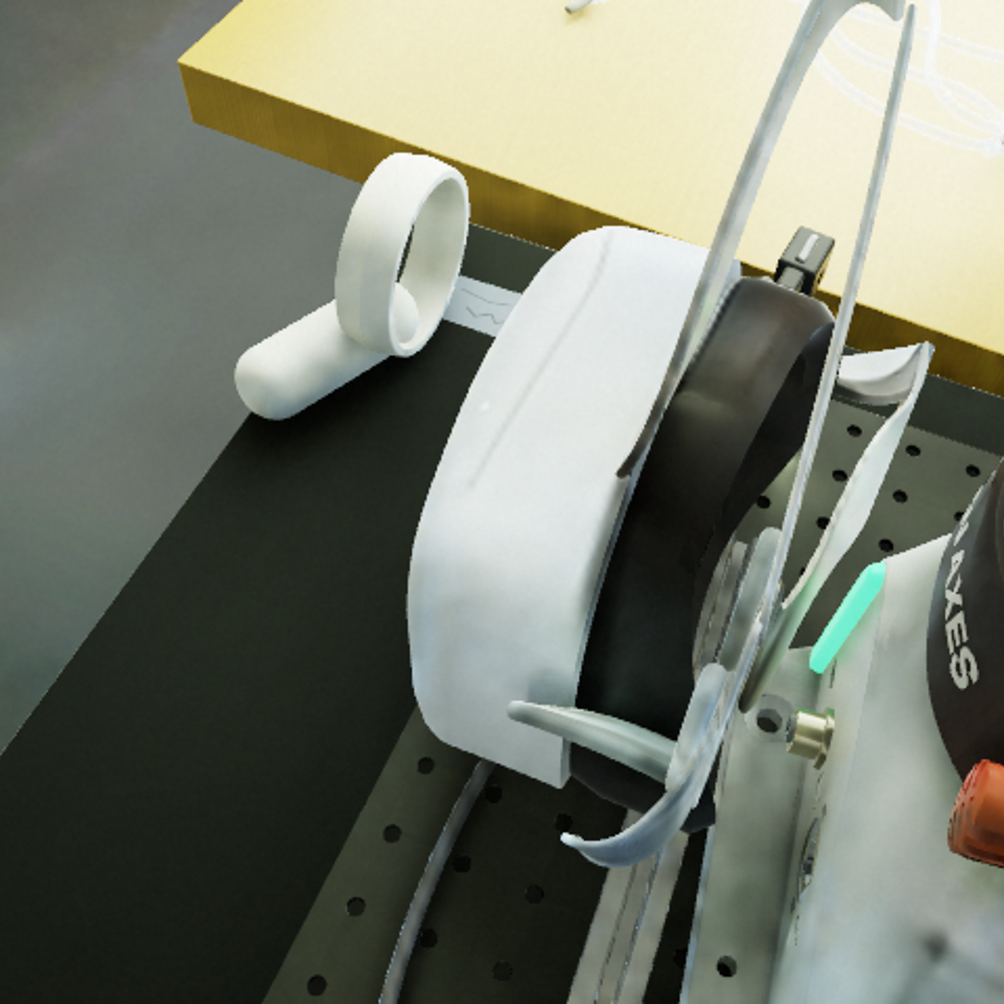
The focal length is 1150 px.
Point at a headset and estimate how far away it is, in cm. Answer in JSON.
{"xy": [515, 597], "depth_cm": 30.1}
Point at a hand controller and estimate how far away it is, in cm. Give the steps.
Position in the image: (327, 358)
Endpoints: (284, 418), (459, 172)
Apparent size = sqrt((459 - 284)^2 + (418 - 172)^2) = 302 px
True size: about 12.4 cm
Distance from the camera = focal length * true size / apparent size = 1150 * 12.4 / 302 = 47.2 cm
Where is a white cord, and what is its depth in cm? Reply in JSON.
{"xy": [1000, 124], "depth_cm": 60.2}
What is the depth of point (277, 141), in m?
0.631
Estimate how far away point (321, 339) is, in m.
0.468
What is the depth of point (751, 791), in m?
0.353
